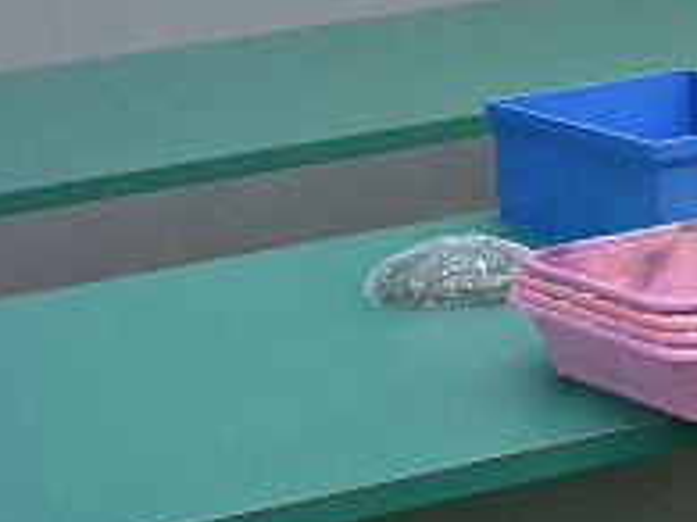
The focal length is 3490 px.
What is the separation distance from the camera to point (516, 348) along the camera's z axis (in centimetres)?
308.5

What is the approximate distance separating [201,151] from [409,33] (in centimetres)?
81.4

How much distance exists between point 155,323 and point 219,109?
1.134 m

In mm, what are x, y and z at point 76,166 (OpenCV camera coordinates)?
(-316, -110, 4084)

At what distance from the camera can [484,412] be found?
288.3 centimetres

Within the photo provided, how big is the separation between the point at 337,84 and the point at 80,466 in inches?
68.71

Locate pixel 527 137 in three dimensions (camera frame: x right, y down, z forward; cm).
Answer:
(18.0, -12.4, 352.3)

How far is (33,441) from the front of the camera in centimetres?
290.2

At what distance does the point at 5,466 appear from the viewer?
2.834 m

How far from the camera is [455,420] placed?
9.409 ft

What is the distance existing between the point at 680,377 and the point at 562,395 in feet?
0.530

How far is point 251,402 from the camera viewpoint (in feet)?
9.755

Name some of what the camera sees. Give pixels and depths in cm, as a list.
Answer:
- nested basket (562, 291): 289.0 cm

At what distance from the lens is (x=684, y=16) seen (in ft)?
15.879

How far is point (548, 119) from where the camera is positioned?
11.368 feet
